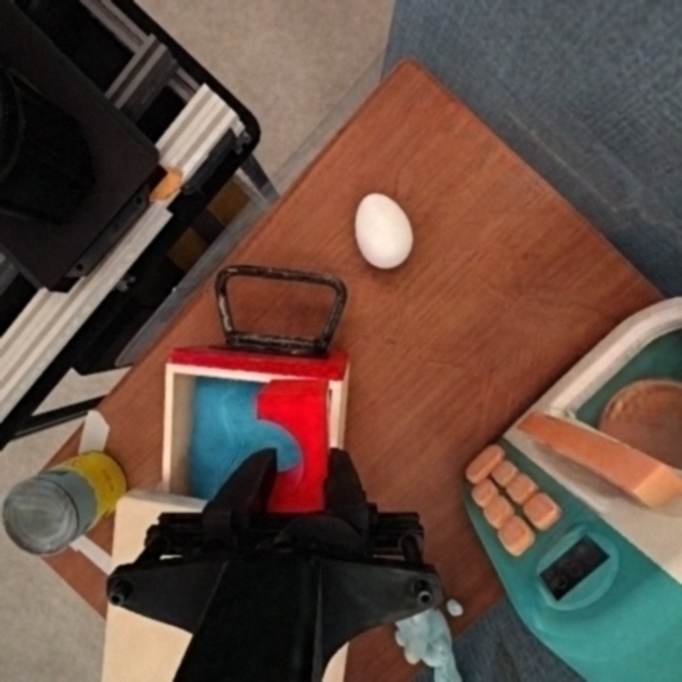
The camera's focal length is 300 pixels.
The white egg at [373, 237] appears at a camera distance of twenty-two centimetres.
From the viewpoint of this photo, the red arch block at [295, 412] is twelve centimetres away.
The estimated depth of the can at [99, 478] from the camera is twenty-six centimetres.
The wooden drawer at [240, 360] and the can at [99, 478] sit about twenty centimetres from each other.
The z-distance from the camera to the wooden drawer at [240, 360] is eighteen centimetres.
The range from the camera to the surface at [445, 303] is twenty-six centimetres.
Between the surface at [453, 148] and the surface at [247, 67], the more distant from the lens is the surface at [247, 67].
